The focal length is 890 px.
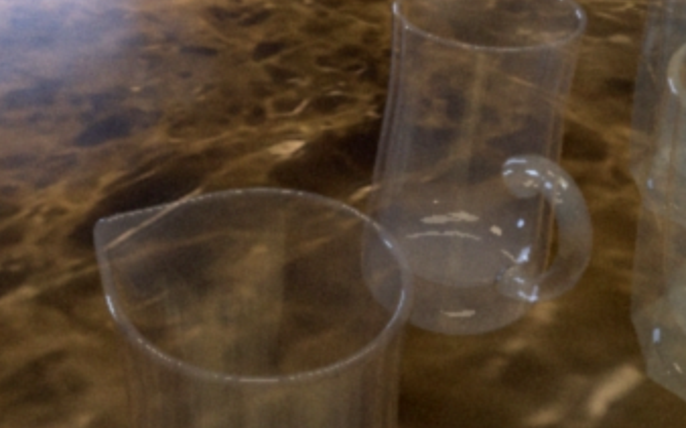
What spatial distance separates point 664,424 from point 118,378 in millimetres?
142

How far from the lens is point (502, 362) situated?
251mm

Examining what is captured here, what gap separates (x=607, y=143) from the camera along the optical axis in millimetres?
349

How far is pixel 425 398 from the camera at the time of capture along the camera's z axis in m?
0.24

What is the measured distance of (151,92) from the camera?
36.8cm

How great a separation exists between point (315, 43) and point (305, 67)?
0.03 meters

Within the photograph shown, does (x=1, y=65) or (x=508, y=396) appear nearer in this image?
(x=508, y=396)

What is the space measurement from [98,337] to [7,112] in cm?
14.2

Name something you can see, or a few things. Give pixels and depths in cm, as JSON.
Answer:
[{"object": "clear glass container", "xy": [252, 311], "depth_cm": 17.1}]

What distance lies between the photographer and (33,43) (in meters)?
0.40

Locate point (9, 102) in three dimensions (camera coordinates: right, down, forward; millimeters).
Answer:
(-137, -46, 356)

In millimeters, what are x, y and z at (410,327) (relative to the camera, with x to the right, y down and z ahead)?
(19, 33, 260)

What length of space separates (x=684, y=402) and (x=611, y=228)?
0.08 m

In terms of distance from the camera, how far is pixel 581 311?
0.885 ft

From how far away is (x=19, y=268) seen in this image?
272 mm

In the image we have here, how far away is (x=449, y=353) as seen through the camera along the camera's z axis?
9.93 inches
